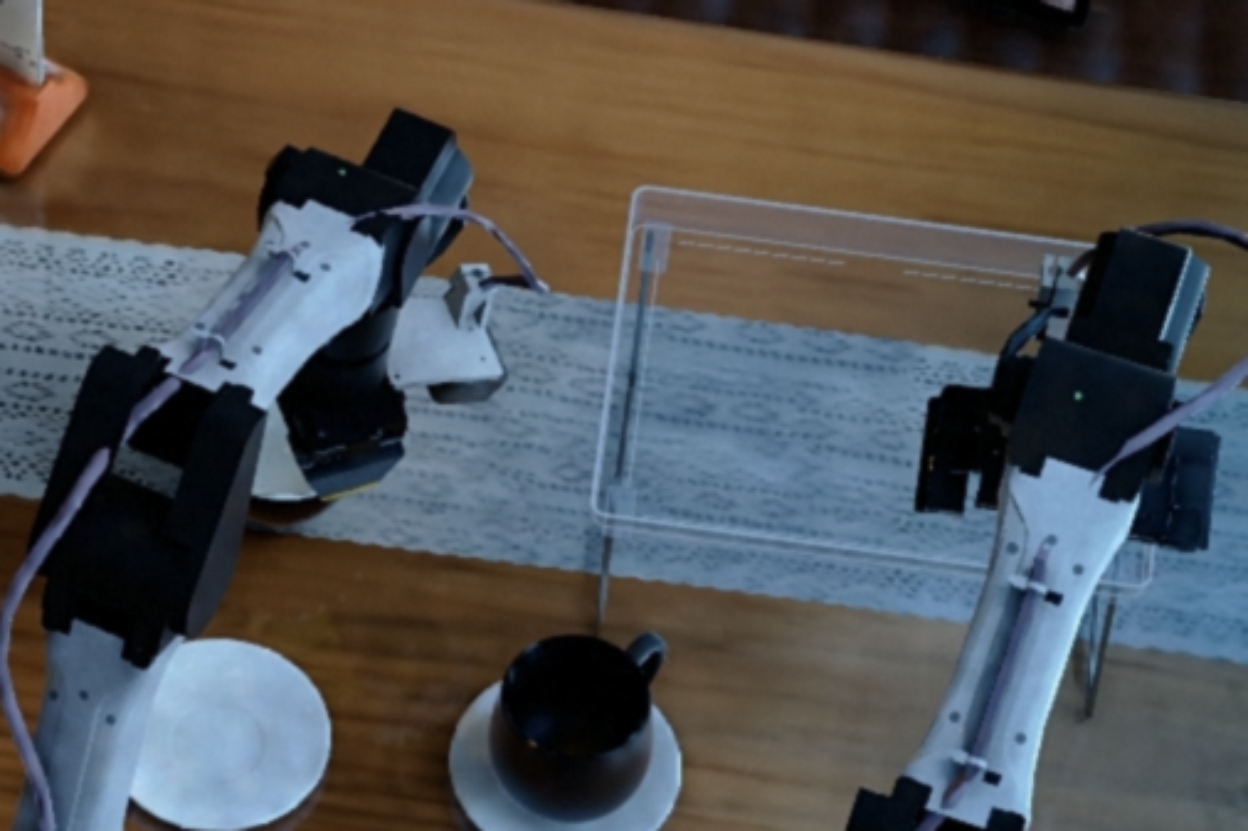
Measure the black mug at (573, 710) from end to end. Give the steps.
True span ≈ 10.7 cm
Edges: (559, 823), (584, 634)
Span in the image = √((584 - 559)² + (823 - 634)²) = 191 px
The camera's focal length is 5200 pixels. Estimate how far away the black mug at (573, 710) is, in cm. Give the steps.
Depth = focal length · true span / span in the image = 5200 · 10.7 / 191 = 291.3 cm
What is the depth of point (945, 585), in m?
3.054
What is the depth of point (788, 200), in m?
3.206
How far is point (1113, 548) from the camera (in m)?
2.453
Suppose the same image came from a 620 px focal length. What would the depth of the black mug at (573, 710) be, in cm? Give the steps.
Depth = focal length · true span / span in the image = 620 · 10.7 / 191 = 34.7 cm
